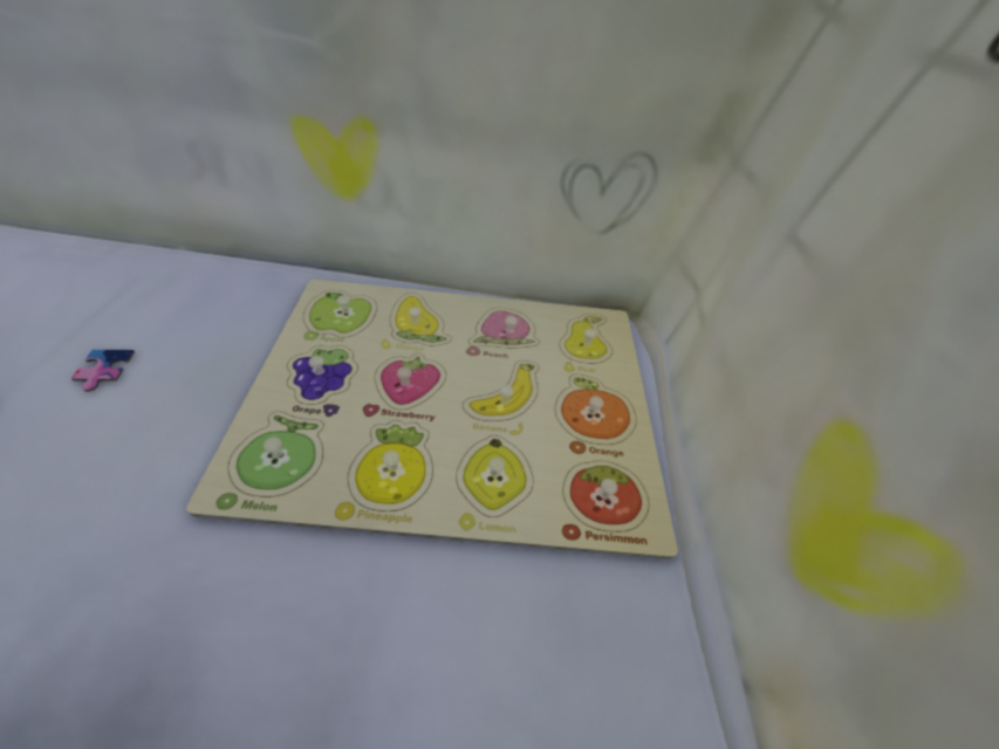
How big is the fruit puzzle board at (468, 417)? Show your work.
Physical span: about 30.2 cm
Edges: (246, 397), (653, 434)
Span in the image = sqrt((653 - 246)^2 + (434 - 397)^2) = 409 px
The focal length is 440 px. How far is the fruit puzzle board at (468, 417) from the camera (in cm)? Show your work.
Distance = focal length * physical span / span in the image = 440 * 30.2 / 409 = 32.5 cm
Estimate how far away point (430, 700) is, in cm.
21.8
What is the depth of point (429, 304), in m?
0.40
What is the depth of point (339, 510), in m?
0.27
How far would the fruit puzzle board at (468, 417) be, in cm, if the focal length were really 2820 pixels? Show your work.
Distance = focal length * physical span / span in the image = 2820 * 30.2 / 409 = 208.2 cm
